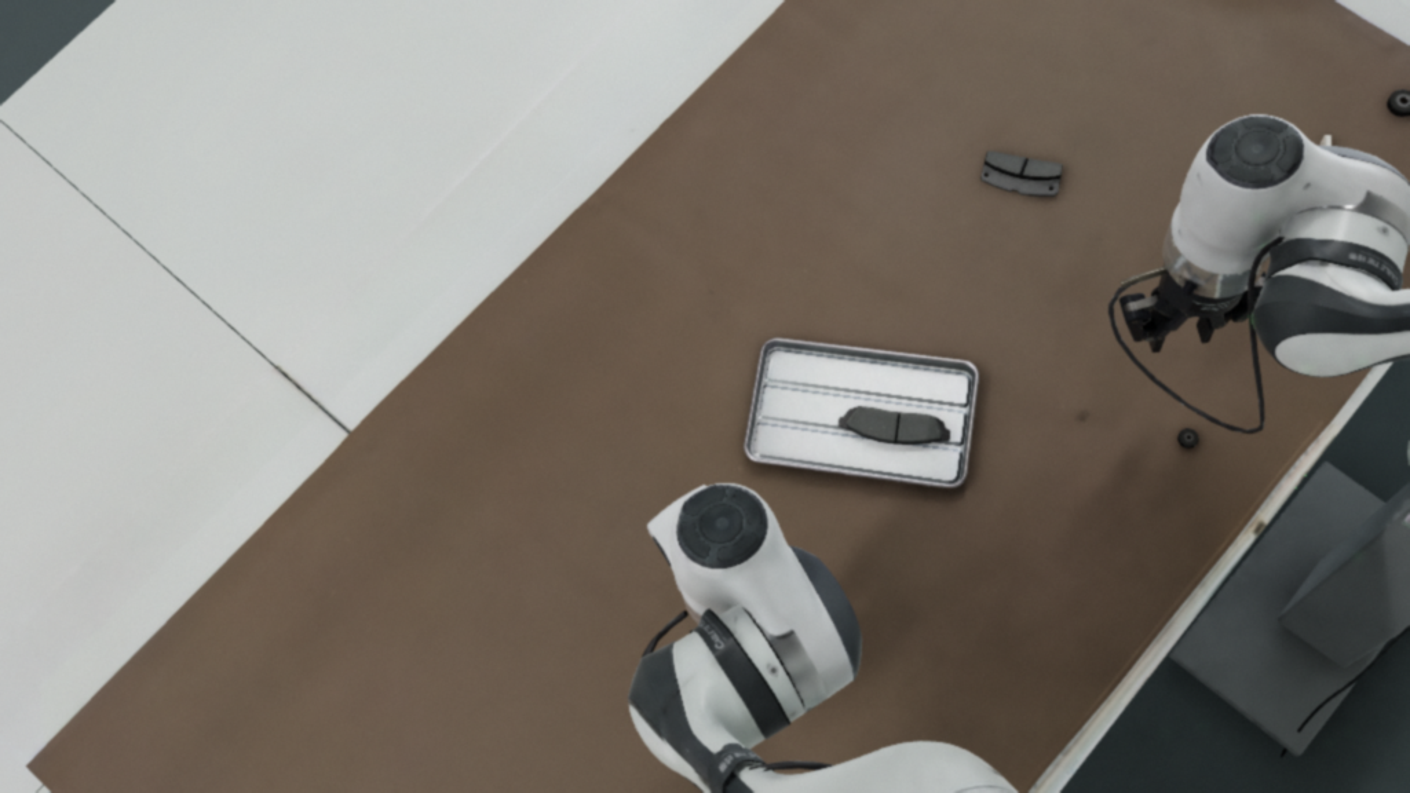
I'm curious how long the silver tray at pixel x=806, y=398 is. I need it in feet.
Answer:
0.8 feet
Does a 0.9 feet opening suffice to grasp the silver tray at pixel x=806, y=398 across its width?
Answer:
Yes
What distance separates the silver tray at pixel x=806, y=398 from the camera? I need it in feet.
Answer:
5.2 feet
